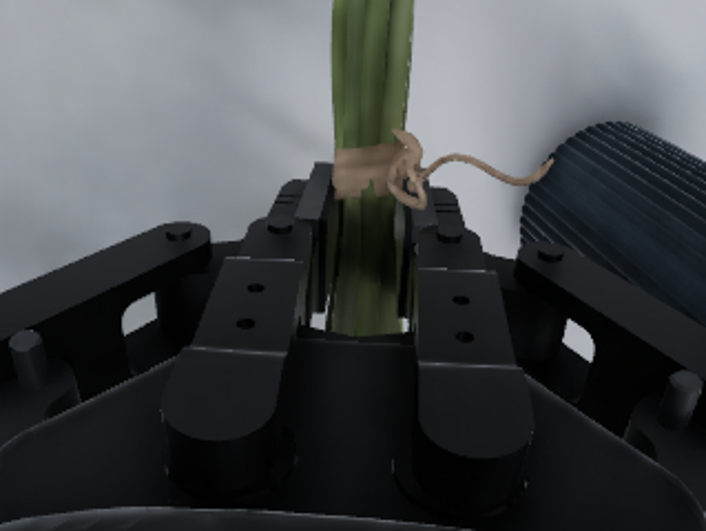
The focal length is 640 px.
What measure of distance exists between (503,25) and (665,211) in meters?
0.108

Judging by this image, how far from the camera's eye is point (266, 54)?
24.6cm

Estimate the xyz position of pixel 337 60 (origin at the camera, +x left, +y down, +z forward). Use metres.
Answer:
(0.003, -0.044, 0.133)

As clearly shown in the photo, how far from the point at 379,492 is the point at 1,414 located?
0.172 feet

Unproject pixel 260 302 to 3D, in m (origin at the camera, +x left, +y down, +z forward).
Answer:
(0.013, 0.005, 0.086)

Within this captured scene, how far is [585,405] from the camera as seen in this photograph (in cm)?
10.2

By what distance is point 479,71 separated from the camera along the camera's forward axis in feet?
0.886

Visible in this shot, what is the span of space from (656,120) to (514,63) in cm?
9.6

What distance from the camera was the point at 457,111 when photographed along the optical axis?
0.910 feet

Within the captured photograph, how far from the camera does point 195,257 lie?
0.362ft

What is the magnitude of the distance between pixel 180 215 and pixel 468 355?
21.7 cm

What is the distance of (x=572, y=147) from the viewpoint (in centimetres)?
29.0

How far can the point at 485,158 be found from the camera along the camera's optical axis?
0.293 metres

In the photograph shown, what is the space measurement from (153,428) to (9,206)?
22.6cm

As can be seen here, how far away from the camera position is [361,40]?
13.1 centimetres

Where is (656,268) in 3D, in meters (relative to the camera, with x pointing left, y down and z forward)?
(-0.112, 0.005, 0.219)

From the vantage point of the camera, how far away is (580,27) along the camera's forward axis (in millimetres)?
270
